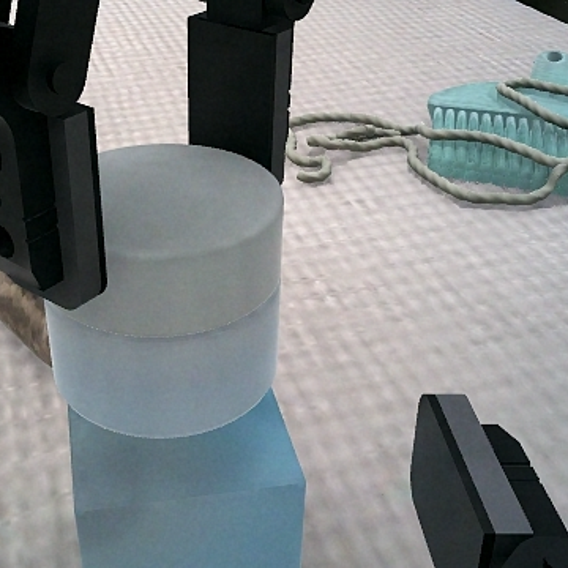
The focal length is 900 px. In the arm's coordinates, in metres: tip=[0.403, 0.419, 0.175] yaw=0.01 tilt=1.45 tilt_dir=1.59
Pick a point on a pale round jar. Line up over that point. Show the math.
Pale round jar: pixel (198, 401)
Going straight down, the gripper lands: below the picture
Offset right in the picture ~ 0.004 m
Offset up in the picture ~ 0.015 m
Picture right, in the arm's axes = (cos(yaw), sin(yaw)) = (cos(0.01), sin(0.01)) = (1.000, 0.010)
Picture up, in the arm's axes = (-sin(yaw), cos(yaw)) = (-0.010, 1.000)
Move = offset right * picture right + offset up * picture up = 0.004 * (1.000, 0.010) + 0.015 * (-0.010, 1.000) = (0.004, 0.015) m
Target = tip + move = (0.403, 0.419) + (0.004, 0.015) = (0.407, 0.434) m
Length of the move = sqrt(0.004**2 + 0.015**2) = 0.016 m
Already lined up (within 0.02 m)? 0.016 < 0.02, so yes
